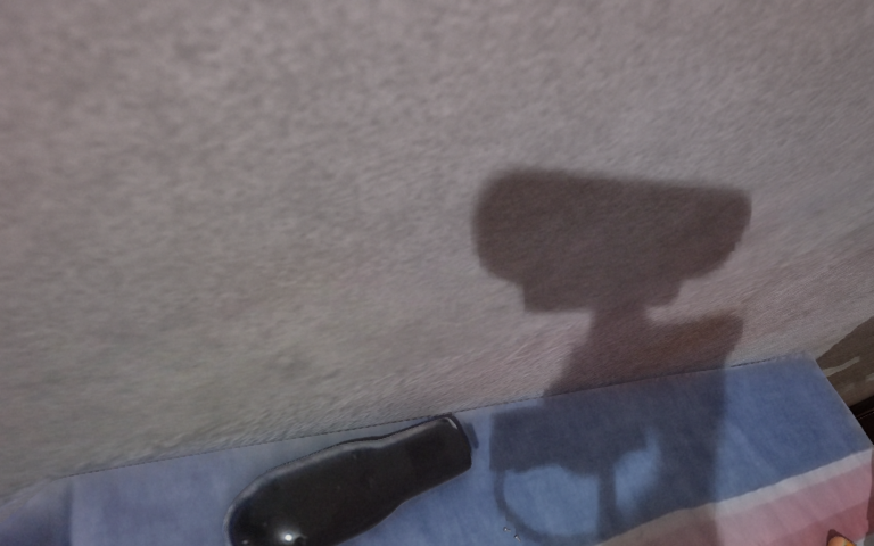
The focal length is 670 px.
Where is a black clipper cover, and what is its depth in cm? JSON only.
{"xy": [368, 489], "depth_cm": 33.0}
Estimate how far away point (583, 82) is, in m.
0.18
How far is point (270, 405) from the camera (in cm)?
29.6
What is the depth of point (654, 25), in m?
0.17
